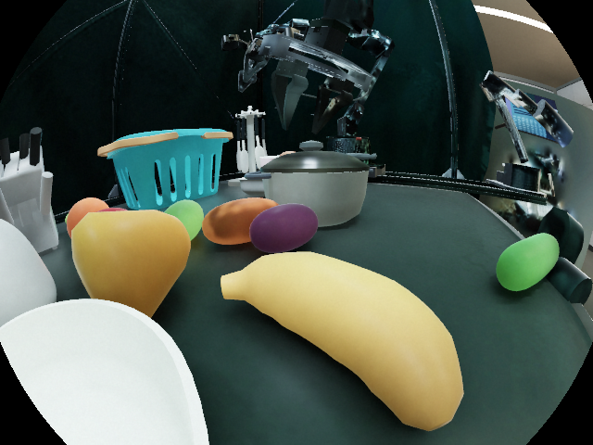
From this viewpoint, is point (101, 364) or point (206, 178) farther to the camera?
point (206, 178)

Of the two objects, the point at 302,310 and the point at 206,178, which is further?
the point at 206,178

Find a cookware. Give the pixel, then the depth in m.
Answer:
[334, 161], 0.186 m

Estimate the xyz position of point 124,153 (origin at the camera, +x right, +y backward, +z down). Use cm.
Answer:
(-27.4, -26.4, -11.0)

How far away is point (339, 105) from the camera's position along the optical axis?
10.08 inches

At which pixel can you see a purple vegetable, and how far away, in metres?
(292, 227), 0.144 metres

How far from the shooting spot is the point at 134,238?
0.223ft

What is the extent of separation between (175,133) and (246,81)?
0.825 feet

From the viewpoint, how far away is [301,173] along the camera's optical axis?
7.14 inches

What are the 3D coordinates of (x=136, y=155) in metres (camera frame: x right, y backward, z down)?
(-0.247, -0.267, -0.104)

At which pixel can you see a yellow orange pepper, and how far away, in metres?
(132, 262), 0.062 metres

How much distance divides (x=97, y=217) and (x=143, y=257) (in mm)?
25

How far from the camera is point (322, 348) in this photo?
6.1 centimetres

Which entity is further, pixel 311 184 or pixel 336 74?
pixel 336 74

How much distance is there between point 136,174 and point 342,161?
1.012 ft

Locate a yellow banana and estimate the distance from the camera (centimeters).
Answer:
[286,287], 7.1 centimeters

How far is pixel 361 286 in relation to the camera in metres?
0.061

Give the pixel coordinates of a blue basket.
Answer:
(182, 141)

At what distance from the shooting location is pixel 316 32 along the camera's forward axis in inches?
7.72

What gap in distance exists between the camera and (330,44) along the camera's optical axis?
0.632ft

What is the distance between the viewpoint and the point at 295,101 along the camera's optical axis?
225 millimetres
